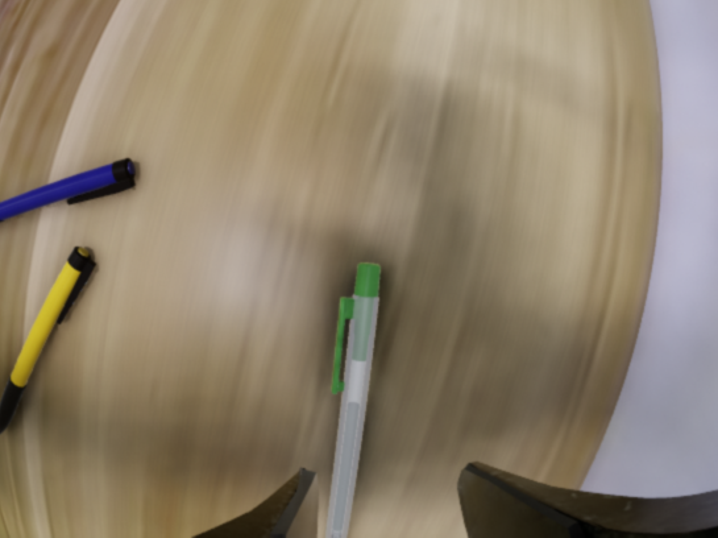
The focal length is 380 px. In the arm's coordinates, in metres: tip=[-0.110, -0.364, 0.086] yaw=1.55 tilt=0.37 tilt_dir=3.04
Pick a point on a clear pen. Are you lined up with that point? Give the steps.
Clear pen: at (353, 416)
Where the gripper would land: (370, 391)
Offset right in the image ≈ -0.007 m
Offset up in the image ≈ -0.006 m
Image right, in the arm's axes = (cos(yaw), sin(yaw)) = (cos(1.55), sin(1.55)) = (0.021, 1.000)
Image up, in the arm's axes = (-sin(yaw), cos(yaw)) = (-1.000, 0.021)
Move = offset right * image right + offset up * image up = -0.007 * (0.021, 1.000) + (-0.006) * (-1.000, 0.021) = (0.006, -0.007) m
New position = tip + move = (-0.110, -0.364) + (0.006, -0.007) = (-0.104, -0.371) m
Length of the move = sqrt(0.006^2 + (-0.007)^2) = 0.009 m
Lined up (within 0.02 m)? 0.009 < 0.02, so yes
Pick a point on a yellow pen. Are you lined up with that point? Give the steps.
Yellow pen: at (48, 315)
Where the gripper would land: (370, 391)
Offset right in the image ≈ -0.150 m
Offset up in the image ≈ 0.026 m
Image right, in the arm's axes = (cos(yaw), sin(yaw)) = (cos(1.55), sin(1.55)) = (0.021, 1.000)
Image up, in the arm's axes = (-sin(yaw), cos(yaw)) = (-1.000, 0.021)
Move = offset right * image right + offset up * image up = -0.150 * (0.021, 1.000) + 0.026 * (-1.000, 0.021) = (-0.029, -0.149) m
New position = tip + move = (-0.110, -0.364) + (-0.029, -0.149) = (-0.139, -0.513) m
Length of the move = sqrt((-0.029)^2 + (-0.149)^2) = 0.152 m
Lined up (within 0.02 m)? 0.152 >= 0.02, so no
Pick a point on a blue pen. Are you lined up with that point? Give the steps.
Blue pen: at (102, 185)
Where the gripper would land: (370, 391)
Offset right in the image ≈ -0.118 m
Offset up in the image ≈ 0.087 m
Image right, in the arm's axes = (cos(yaw), sin(yaw)) = (cos(1.55), sin(1.55)) = (0.021, 1.000)
Image up, in the arm's axes = (-sin(yaw), cos(yaw)) = (-1.000, 0.021)
Move = offset right * image right + offset up * image up = -0.118 * (0.021, 1.000) + 0.087 * (-1.000, 0.021) = (-0.089, -0.116) m
New position = tip + move = (-0.110, -0.364) + (-0.089, -0.116) = (-0.199, -0.480) m
Length of the move = sqrt((-0.089)^2 + (-0.116)^2) = 0.146 m
Lined up (within 0.02 m)? 0.146 >= 0.02, so no
